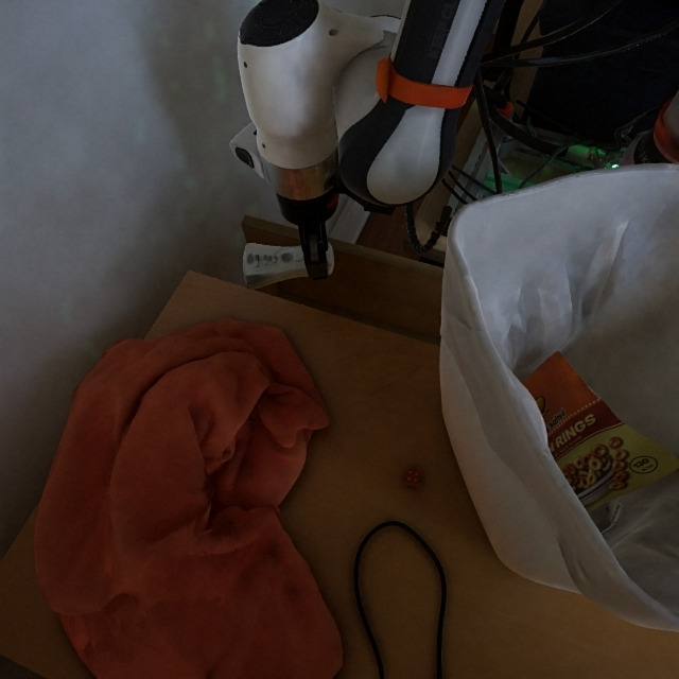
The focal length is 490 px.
farther one between pixel 204,283 and the orange towel at 153,589:
pixel 204,283
pixel 274,463 to the orange towel at 153,589 straight line:
172 millimetres
line length pixel 220,434 to pixel 49,245:
282 millimetres
farther from camera (pixel 112,226 vs pixel 517,595):
pixel 112,226
deeper of pixel 220,434 and pixel 667,525:
pixel 220,434
pixel 274,463 distance from viewpoint:
509 millimetres
range to pixel 49,245:
523 millimetres
